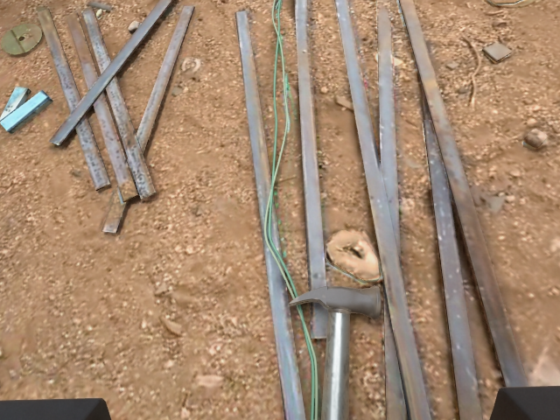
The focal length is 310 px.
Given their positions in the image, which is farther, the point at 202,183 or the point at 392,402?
the point at 202,183

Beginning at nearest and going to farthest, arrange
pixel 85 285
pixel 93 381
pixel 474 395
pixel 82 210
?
pixel 474 395
pixel 93 381
pixel 85 285
pixel 82 210

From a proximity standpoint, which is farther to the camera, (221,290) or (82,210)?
(82,210)

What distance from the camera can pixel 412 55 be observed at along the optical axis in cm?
41.9

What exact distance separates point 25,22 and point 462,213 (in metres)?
0.71

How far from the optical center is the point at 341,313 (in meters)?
0.28

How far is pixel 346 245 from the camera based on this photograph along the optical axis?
0.32 meters

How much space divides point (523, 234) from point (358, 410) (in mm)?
246

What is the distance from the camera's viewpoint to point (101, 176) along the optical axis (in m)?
0.39

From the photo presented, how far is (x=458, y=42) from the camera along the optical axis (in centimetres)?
41.8

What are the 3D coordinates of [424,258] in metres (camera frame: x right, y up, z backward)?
(0.153, -0.051, -0.319)

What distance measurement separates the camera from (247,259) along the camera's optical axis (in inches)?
13.41

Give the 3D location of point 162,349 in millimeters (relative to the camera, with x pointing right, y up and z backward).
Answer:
(-119, -141, -318)

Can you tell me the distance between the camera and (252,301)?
32.4 cm

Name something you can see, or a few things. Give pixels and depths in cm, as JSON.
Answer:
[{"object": "rusty metal strip", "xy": [137, 172], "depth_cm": 38.3}, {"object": "tan stone", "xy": [345, 255], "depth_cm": 32.0}, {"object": "long metal strip", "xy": [417, 397], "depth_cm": 26.5}]

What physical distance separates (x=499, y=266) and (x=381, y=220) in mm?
125

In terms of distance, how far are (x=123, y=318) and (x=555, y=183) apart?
49.3 centimetres

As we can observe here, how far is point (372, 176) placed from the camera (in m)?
0.35
